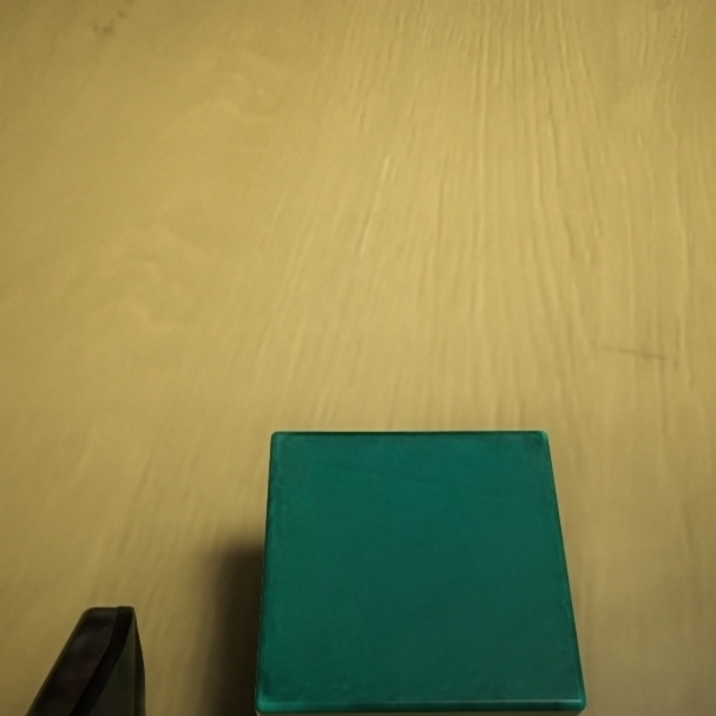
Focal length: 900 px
Looking at this photo, what's the depth of point <28, 416> (centimetres)? Reply in plain English.
About 22.3 cm from the camera.
Need depth of point <491, 24> from the camera. I need it in centimetres. Reply in plain English.
The depth is 32.2 cm.
What's the z-distance of point <178, 47> from the camera (centimetres)? Reply in plain English.
It's about 31.2 cm away.
Tell me the distance between the camera and point <6, 26>. I need it in centimetres. Reply in plain English.
Depth: 31.9 cm.
Which sits in front relative to the camera, point <681, 243> or point <244, 64>? Reply in plain English.
Point <681, 243> is closer to the camera.
depth from camera for point <398, 418>
I need it in centimetres. Reply in plain English.
I'd say 22.4 cm.
Any idea how far point <398, 418> is from point <28, 416> (centimetres)? Reply in plain English.
About 9.2 cm, straight-line.
What's the length of the vector from point <244, 64> to point <681, 243> (centimetres)? Reply in plain English.
Just about 15.6 cm.
